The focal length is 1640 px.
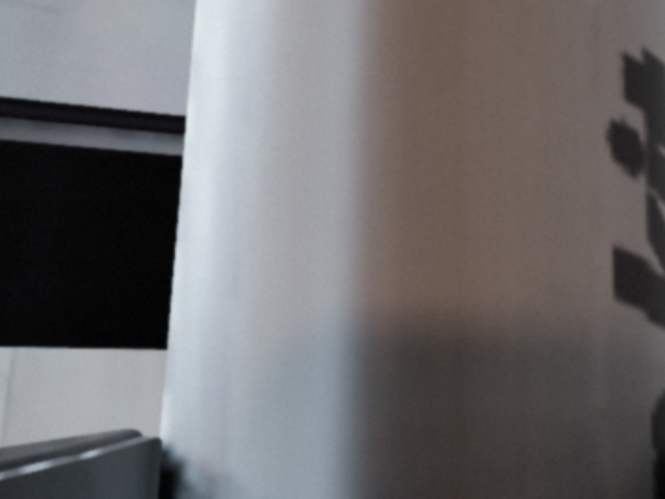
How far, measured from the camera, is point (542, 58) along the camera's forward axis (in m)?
0.096

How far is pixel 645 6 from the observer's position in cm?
10.2

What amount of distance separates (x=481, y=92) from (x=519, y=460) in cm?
2.2

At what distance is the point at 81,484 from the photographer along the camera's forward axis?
8.0cm

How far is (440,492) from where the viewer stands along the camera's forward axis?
8.5cm

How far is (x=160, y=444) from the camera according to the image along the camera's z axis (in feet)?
0.325

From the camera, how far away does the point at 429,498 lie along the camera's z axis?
8.5cm

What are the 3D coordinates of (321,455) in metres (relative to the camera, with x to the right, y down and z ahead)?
(-0.001, 0.011, 0.087)

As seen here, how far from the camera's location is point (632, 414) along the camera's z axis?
9.0cm

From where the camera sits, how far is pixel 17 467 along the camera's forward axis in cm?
7.3

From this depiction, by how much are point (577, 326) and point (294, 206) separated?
18mm

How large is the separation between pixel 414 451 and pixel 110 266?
1.081 feet

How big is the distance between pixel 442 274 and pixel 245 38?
22mm

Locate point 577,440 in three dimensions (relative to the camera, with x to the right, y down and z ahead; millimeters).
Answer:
(13, 10, 88)

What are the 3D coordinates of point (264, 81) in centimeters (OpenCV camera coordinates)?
(-0.4, -1.0, 9.9)

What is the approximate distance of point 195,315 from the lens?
9.8 centimetres

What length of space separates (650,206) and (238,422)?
28 mm
